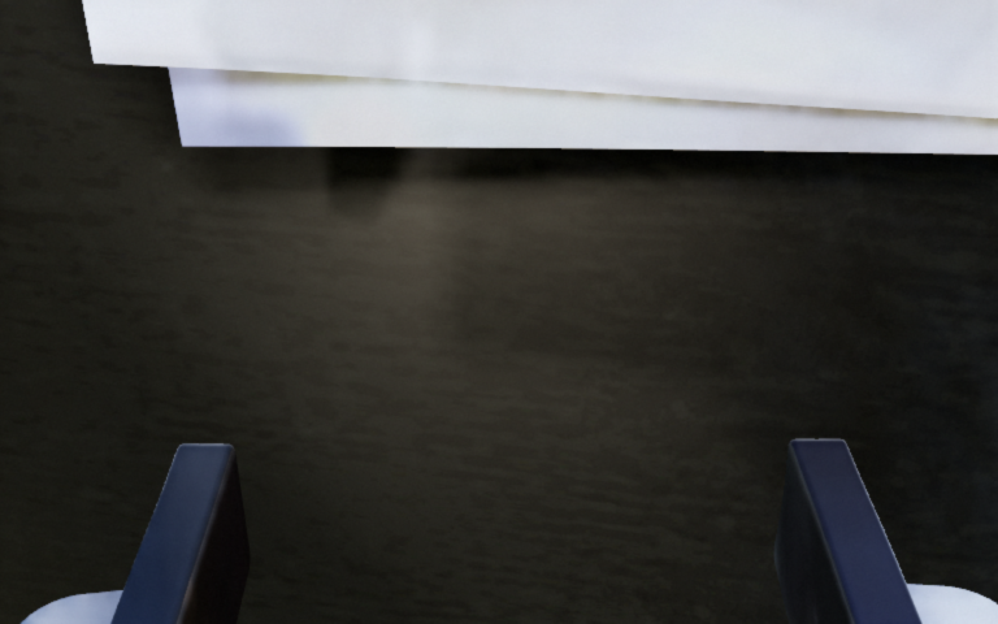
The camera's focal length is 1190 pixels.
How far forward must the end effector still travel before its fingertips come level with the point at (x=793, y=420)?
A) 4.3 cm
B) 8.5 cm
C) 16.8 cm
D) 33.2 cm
A
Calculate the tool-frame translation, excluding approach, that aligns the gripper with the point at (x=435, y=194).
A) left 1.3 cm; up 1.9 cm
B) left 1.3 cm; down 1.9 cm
A
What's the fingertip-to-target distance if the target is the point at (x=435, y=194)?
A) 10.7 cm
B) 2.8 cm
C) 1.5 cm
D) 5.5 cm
D
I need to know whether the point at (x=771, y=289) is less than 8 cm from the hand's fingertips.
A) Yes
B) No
A
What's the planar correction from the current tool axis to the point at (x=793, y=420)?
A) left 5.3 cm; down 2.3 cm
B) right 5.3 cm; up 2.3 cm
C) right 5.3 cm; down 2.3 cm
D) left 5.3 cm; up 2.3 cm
C
